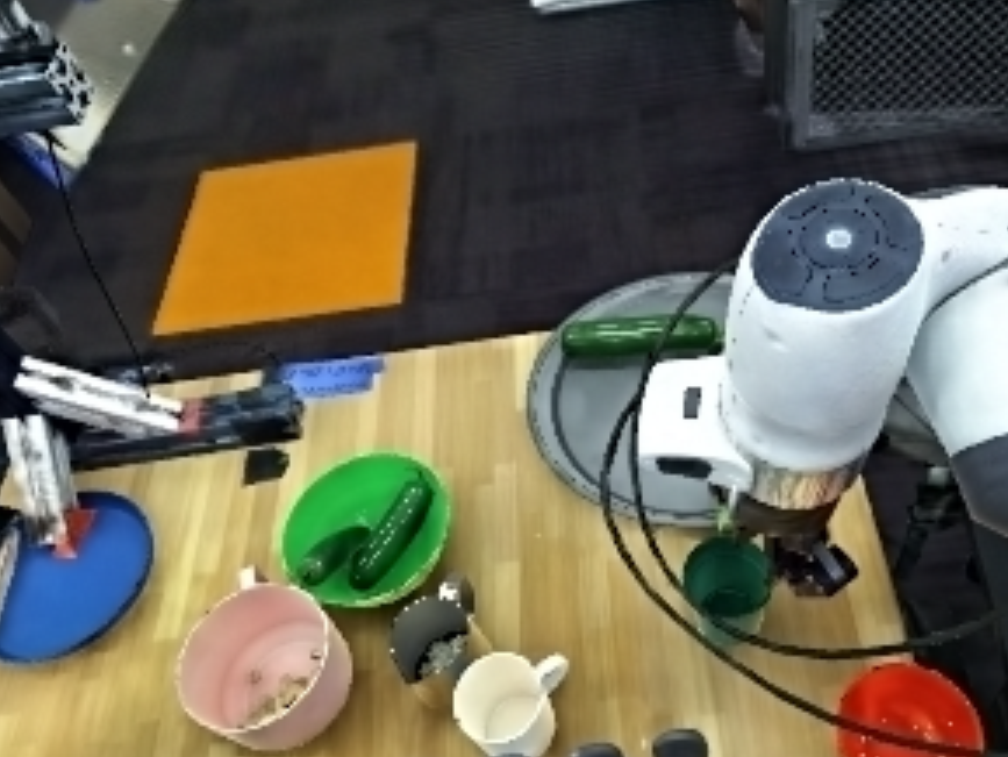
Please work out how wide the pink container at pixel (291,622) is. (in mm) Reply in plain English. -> The true width of the pink container at pixel (291,622) is 142 mm.
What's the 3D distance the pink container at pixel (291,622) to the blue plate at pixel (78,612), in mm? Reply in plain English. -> The pink container at pixel (291,622) and the blue plate at pixel (78,612) sit about 231 mm from each other.
